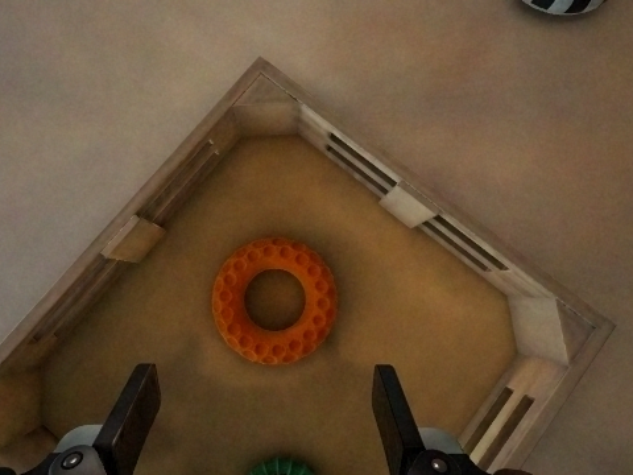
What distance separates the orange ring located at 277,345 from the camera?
24.4cm or so.
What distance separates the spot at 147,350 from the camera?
25.7cm or so.
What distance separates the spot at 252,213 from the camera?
27.8cm or so.
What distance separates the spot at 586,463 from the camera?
27.6cm or so.
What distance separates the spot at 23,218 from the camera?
26.7cm or so.
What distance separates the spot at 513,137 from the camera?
30.8cm or so.
